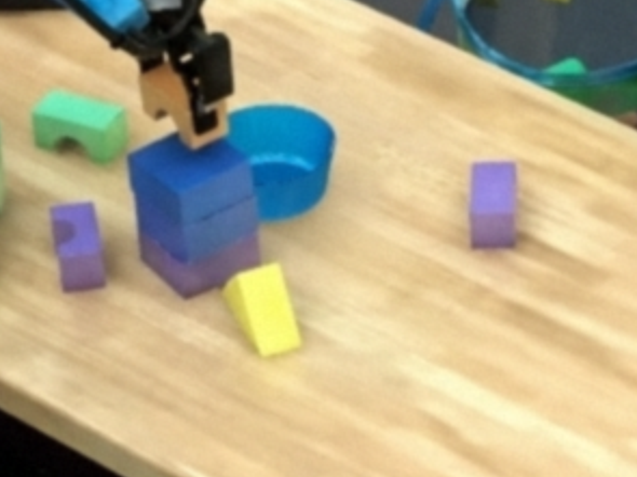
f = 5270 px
The orange arch at pixel (163, 89) sits 4.4 m from the camera.
The z-distance from the camera to the blue block at pixel (210, 178) is 4.4 m.
From the lens, the purple arch at pixel (72, 236) is about 4.5 m away.
In camera coordinates, the spot at pixel (268, 20) has a depth of 4.8 m.
From where the picture was taken, the spot at pixel (124, 156) is about 4.6 m away.
From the viewpoint of this photo, the spot at pixel (378, 234) is 4.5 m away.
